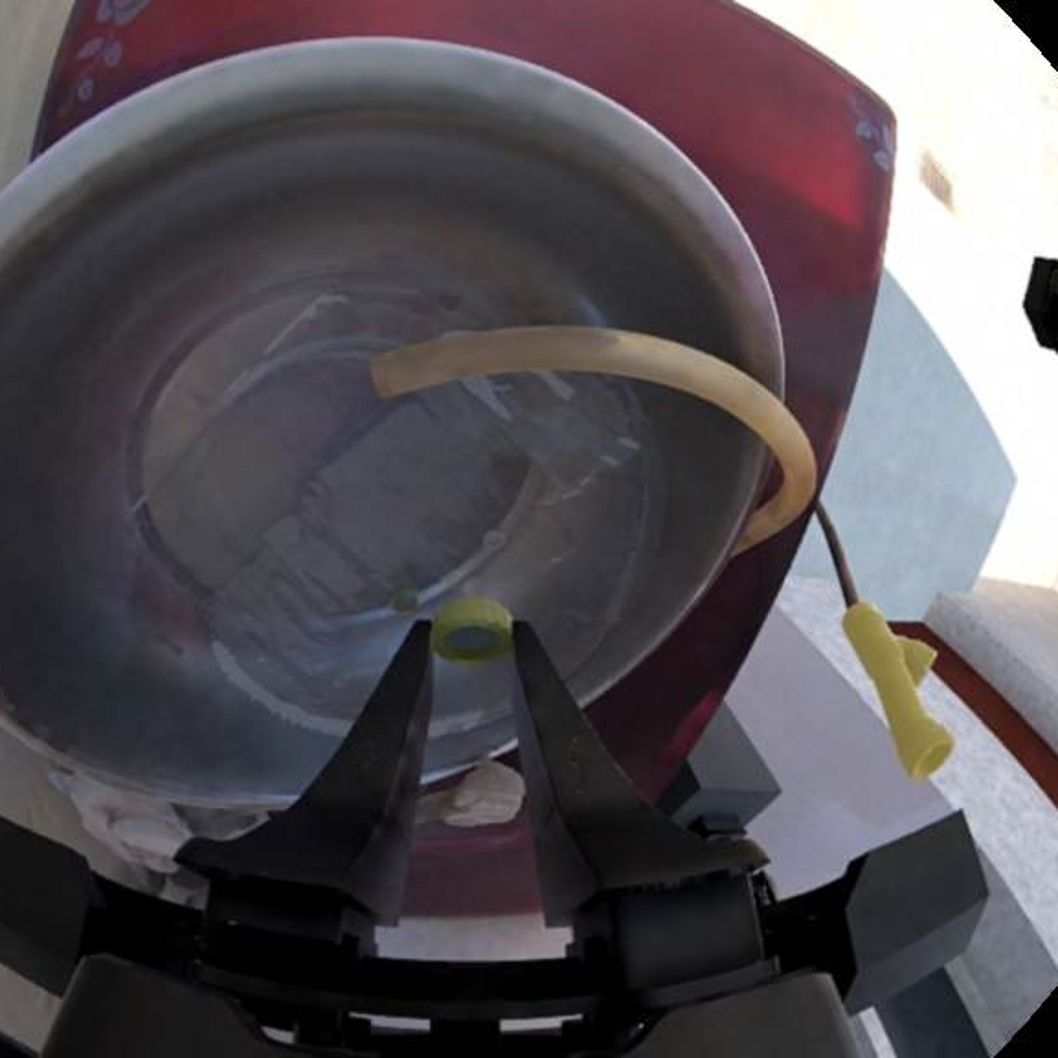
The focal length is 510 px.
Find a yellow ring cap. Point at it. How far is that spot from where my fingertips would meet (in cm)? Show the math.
Where the fingertips would meet: at (468, 632), depth ≈ 12.7 cm
Yellow ring cap: at (452, 618), depth ≈ 11.7 cm
Forward = object depth - fingertip depth = 11.7 - 12.7 = -1.0 cm
Right of the fingertips ≈ -0.3 cm
Down from the fingertips ≈ -0.5 cm
Total distance = √(forward² + right² + down²) = √((-1.0)² + (-0.3)² + (-0.5)²) = 1.2 cm
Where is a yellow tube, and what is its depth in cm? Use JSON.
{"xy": [919, 757], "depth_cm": 9.6}
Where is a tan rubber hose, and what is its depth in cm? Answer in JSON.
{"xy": [579, 355], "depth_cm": 15.1}
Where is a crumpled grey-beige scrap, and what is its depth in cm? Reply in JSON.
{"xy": [487, 794], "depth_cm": 30.1}
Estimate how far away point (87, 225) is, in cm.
7.1
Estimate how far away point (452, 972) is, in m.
0.06
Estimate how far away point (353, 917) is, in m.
0.07
